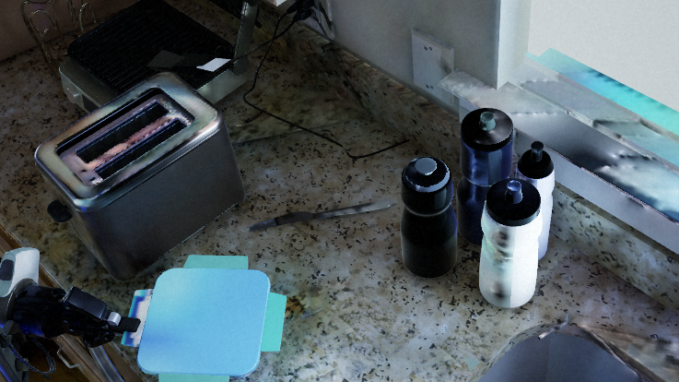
Tell me how far into the scene the table knife at pixel <254, 227> sits, measured from the camera.
4.7 feet
Depth estimate for the silver toaster at pixel <160, 164>, please.
4.2 feet
Tell me how far it is between the white bottle at pixel <514, 249> and the table knife at pixel <254, 227>.
1.5 feet
As seen in the photo, which lies farther from the camera: point <122, 380> or point <88, 32>?
point <88, 32>
Estimate depth: point <144, 77>.
5.2 feet
So how far away from us is the black cycling squeeze bottle at pixel <434, 246> in this picture?
4.1 feet
